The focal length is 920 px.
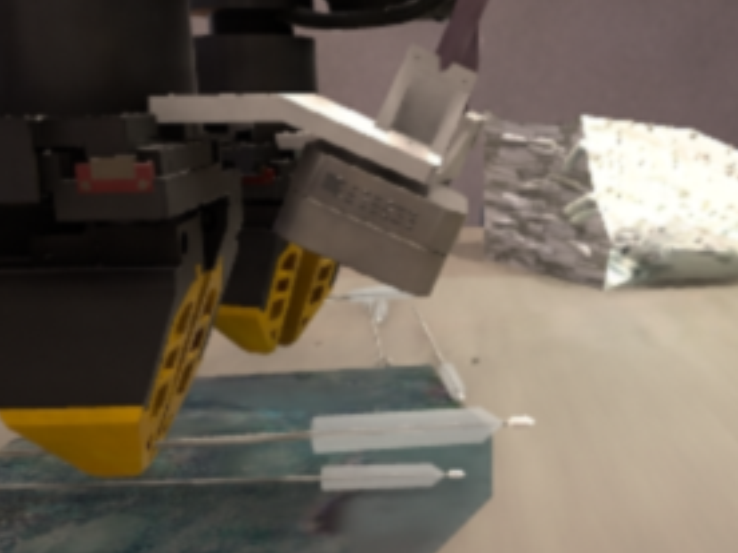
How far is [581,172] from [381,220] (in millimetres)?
665

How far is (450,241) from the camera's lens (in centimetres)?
22.0

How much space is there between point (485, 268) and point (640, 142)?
8.23 inches

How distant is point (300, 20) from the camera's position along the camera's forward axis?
40.4 cm

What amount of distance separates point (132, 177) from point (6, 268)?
5.4 centimetres

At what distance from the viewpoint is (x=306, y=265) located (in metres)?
0.449

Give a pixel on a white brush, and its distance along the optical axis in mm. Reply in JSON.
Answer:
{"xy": [407, 423], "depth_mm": 254}

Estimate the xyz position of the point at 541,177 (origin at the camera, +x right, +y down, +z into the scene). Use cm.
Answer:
(17.2, -9.9, 90.9)

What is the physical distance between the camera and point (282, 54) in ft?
1.334

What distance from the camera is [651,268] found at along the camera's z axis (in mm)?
856

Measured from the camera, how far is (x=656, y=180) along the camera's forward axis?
859 mm

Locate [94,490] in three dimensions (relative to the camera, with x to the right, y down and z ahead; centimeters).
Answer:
(-11.8, 9.3, 41.5)

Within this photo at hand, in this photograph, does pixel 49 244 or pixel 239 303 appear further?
pixel 239 303

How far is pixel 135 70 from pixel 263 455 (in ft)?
0.842

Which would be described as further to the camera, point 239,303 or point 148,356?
point 239,303

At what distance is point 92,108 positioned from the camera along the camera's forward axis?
225 mm

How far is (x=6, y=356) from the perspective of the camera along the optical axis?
235 millimetres

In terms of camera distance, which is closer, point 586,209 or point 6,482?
point 6,482
